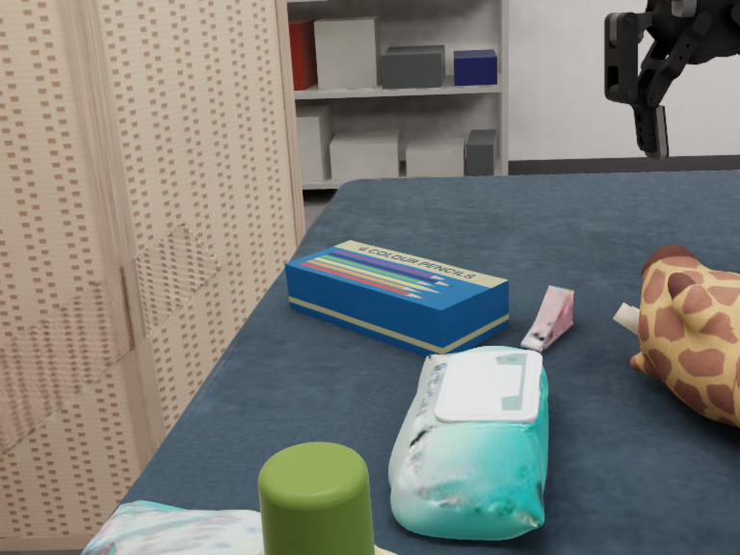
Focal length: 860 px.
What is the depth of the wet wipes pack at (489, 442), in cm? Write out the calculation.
True size ≈ 10.2 cm
Opposite edges: (396, 439), (548, 445)
Size in the image = √((548 - 396)² + (445 - 439)²) = 152 px
Distance = focal length · true size / size in the image = 860 · 10.2 / 152 = 57.7 cm
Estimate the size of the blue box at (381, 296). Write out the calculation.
True size ≈ 23.3 cm
Opposite edges: (285, 272), (505, 328)
Size in the image = √((505 - 285)² + (328 - 272)²) = 227 px
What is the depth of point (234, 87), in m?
1.627
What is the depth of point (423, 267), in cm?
85.1
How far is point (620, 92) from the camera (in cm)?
58.1
